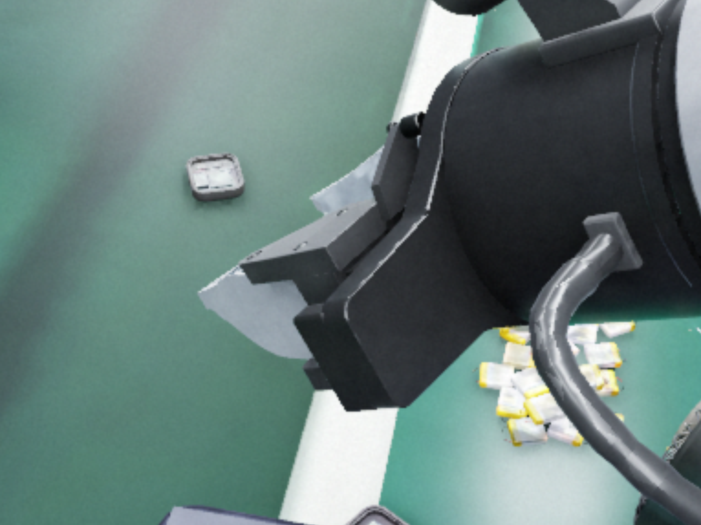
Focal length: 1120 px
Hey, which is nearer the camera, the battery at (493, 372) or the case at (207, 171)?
The battery
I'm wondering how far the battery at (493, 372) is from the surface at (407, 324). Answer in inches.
Roughly 15.7 in
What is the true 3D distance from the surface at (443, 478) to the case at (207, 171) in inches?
Roughly 11.9 in
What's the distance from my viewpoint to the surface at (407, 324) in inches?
Roughly 8.9 in
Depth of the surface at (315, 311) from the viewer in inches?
Roughly 8.7 in
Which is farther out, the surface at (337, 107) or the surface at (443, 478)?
The surface at (337, 107)
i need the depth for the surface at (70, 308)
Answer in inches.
Roughly 26.5 in
